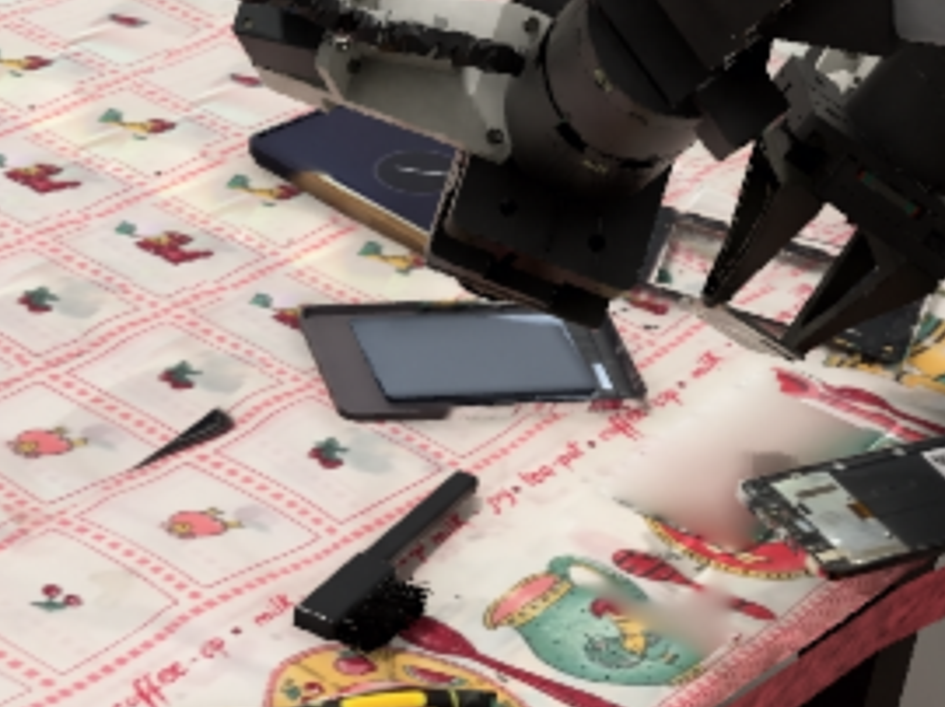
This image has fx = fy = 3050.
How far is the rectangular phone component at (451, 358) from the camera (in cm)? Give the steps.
Physical size ≈ 14.4 cm
Edges: (315, 364), (629, 352)
Size in pixels = √((629 − 315)² + (364 − 352)²) = 314 px
Distance = focal length × physical size / size in pixels = 3050 × 14.4 / 314 = 139.9 cm
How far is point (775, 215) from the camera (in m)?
1.210
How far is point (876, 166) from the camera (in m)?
1.200
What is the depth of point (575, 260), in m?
0.980
